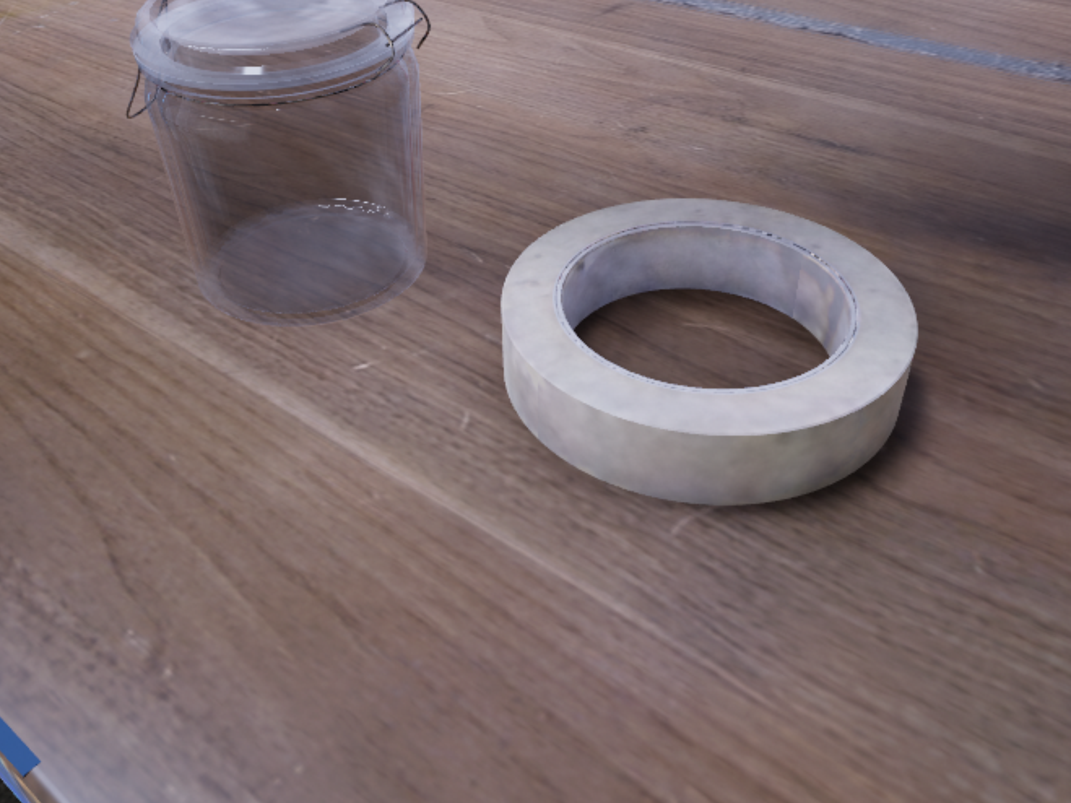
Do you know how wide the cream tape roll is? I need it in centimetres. 11 cm
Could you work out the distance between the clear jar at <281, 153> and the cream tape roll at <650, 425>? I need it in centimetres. 13 cm
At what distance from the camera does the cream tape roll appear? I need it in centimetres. 25 cm
